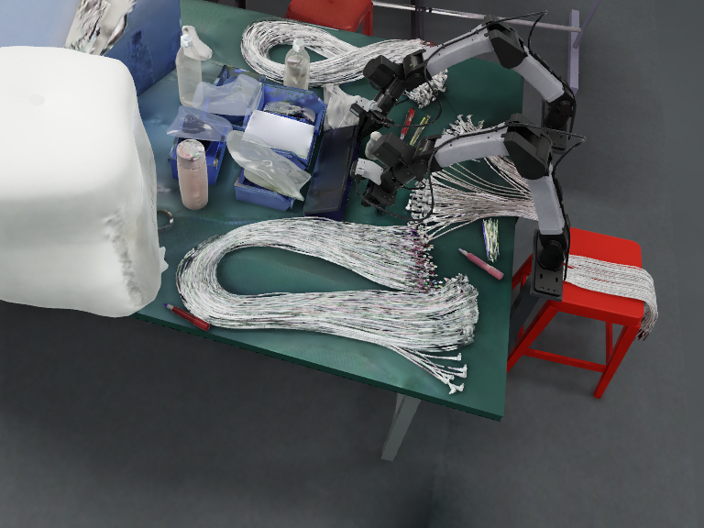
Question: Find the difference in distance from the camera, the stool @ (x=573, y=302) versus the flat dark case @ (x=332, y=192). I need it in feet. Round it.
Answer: 1 ft

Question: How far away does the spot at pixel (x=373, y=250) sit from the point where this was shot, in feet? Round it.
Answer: 6 ft

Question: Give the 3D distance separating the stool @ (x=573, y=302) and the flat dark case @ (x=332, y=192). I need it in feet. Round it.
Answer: 3 ft

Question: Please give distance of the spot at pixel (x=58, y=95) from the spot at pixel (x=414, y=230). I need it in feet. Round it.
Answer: 3 ft

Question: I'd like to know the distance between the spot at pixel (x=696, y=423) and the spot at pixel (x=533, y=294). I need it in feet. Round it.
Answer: 4 ft

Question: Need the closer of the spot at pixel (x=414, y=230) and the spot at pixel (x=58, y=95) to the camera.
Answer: The spot at pixel (x=58, y=95)

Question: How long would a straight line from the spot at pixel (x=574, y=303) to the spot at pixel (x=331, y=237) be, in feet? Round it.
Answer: 3 ft

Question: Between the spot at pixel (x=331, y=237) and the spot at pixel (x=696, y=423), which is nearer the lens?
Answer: The spot at pixel (x=331, y=237)

